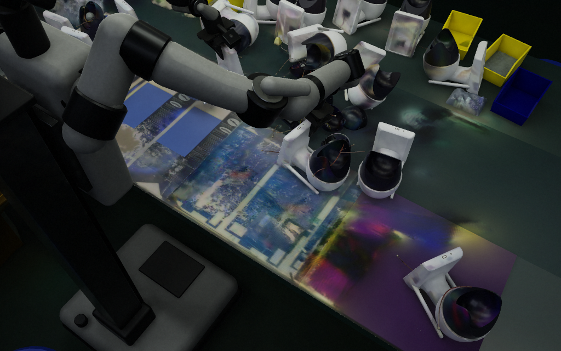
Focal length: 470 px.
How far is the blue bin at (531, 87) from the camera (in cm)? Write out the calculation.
Actual size ~ 18.0 cm
Edges: (504, 117), (535, 73)
Size in pixels = sqrt((535 - 504)**2 + (117 - 73)**2) = 54 px
Distance = focal length * actual size / size in pixels = 470 * 18.0 / 54 = 156.7 cm
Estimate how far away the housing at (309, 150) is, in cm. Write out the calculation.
Actual size ~ 19.6 cm
Edges: (287, 133), (346, 178)
Size in pixels = sqrt((346 - 287)**2 + (178 - 133)**2) = 74 px
Distance = focal length * actual size / size in pixels = 470 * 19.6 / 74 = 124.5 cm
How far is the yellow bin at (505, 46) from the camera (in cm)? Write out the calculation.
Actual size ~ 18.2 cm
Edges: (488, 81), (515, 38)
Size in pixels = sqrt((515 - 488)**2 + (81 - 38)**2) = 51 px
Distance = focal length * actual size / size in pixels = 470 * 18.2 / 51 = 167.7 cm
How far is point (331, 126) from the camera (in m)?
1.459
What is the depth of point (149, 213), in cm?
213.1
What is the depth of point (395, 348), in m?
1.053
